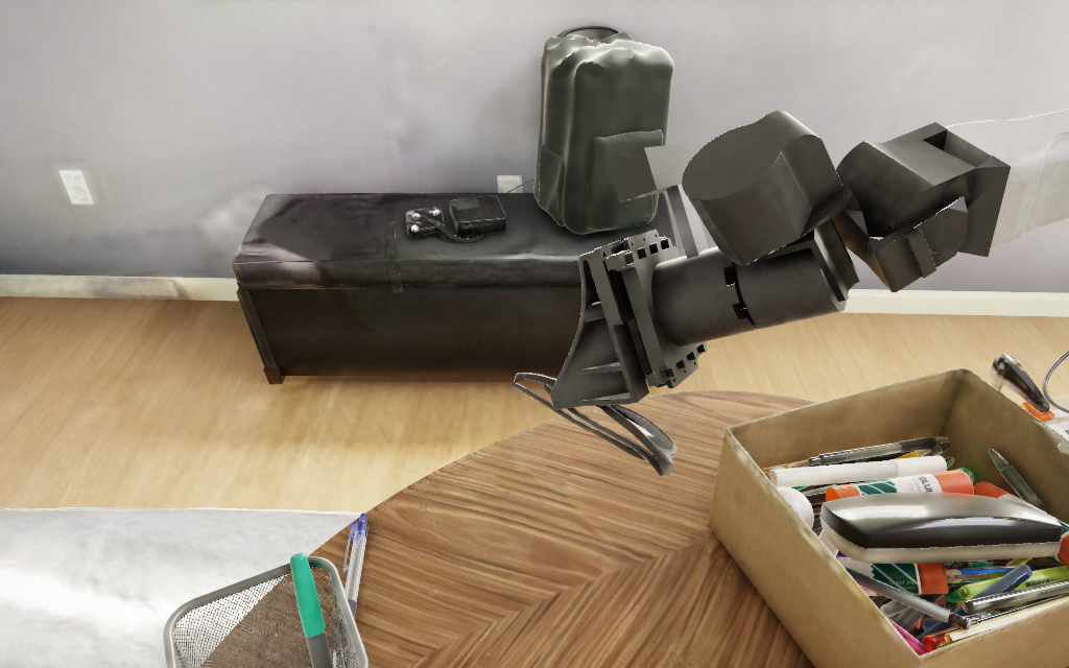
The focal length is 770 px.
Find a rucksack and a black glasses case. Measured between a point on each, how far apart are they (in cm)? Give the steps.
Rucksack: pixel (579, 112), depth ≈ 190.7 cm
Black glasses case: pixel (887, 530), depth ≈ 50.3 cm
Offset in the image plane ≈ 69.0 cm
Depth offset = 190.7 − 50.3 = 140.4 cm
Total distance = √(offset in the image plane² + depth offset²) = √(69.0² + 140.4²) = 156.4 cm
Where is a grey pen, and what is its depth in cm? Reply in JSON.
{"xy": [1013, 595], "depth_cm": 51.2}
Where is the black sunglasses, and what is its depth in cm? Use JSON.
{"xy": [658, 461], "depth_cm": 49.5}
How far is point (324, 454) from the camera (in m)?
2.054
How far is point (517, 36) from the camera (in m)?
2.101
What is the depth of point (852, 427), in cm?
62.9
